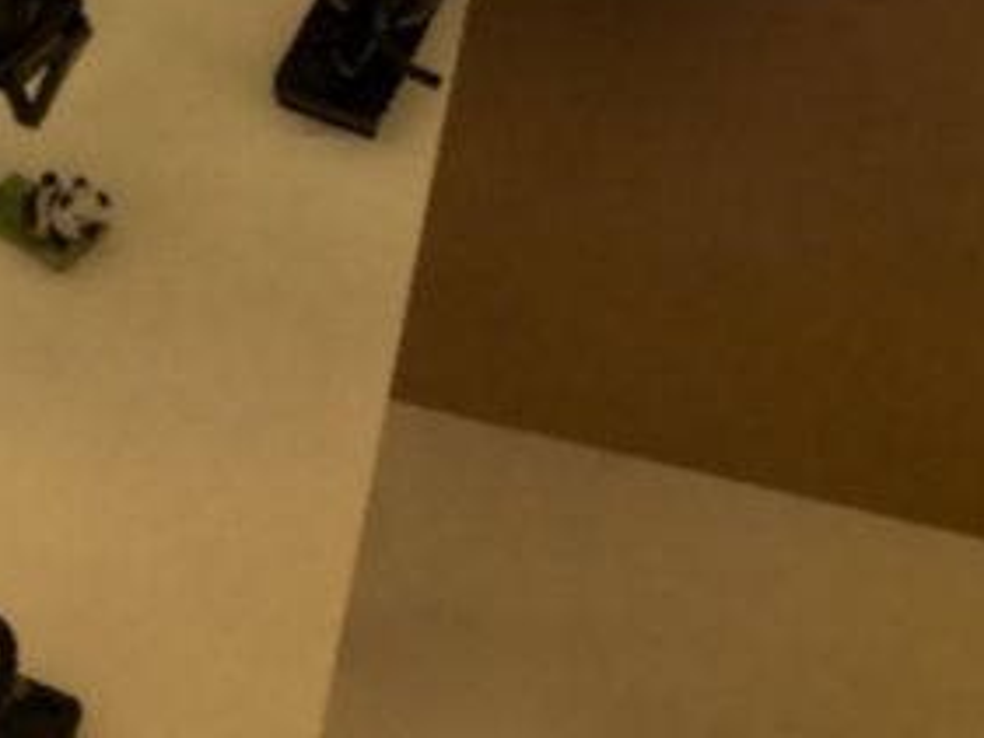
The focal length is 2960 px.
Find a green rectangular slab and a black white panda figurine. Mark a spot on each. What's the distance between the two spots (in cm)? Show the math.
Green rectangular slab: pixel (15, 229), depth ≈ 169.2 cm
Black white panda figurine: pixel (61, 211), depth ≈ 166.0 cm
Offset across the image ≈ 3.1 cm
Depth offset = 169.2 − 166.0 = 3.2 cm
Total distance = √(offset across the image² + depth offset²) = √(3.1² + 3.2²) = 4.5 cm
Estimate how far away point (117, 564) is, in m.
1.555
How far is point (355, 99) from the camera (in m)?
1.752
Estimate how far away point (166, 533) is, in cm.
157.1
